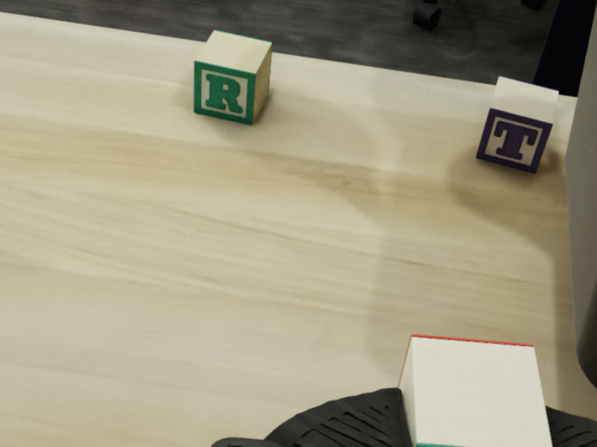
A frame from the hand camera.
Which one is closer up, the spot at (x=563, y=304) or the spot at (x=590, y=26)?
The spot at (x=563, y=304) is in front.

How long would a straight line from the spot at (x=563, y=304) to the spot at (x=9, y=391) be?
The distance is about 0.211 m.

Along the viewing direction, how far away is the spot at (x=421, y=63)?
2.072 m from the camera.

How far is the spot at (x=116, y=159) away from the spot at (x=102, y=220)?
They're about 0.040 m apart.

How far is the spot at (x=102, y=220) from where the picture was taken?
I'd say 0.355 m.

Which sits closer to the camera, the spot at (x=4, y=137) or the spot at (x=9, y=391), in this frame?
The spot at (x=9, y=391), it seems.

How far does the spot at (x=116, y=159) lie from the point of view of this shot?
Roughly 0.385 m from the viewpoint.

Estimate the real-world distance between the spot at (x=590, y=26) and the spot at (x=421, y=63).
0.639 m

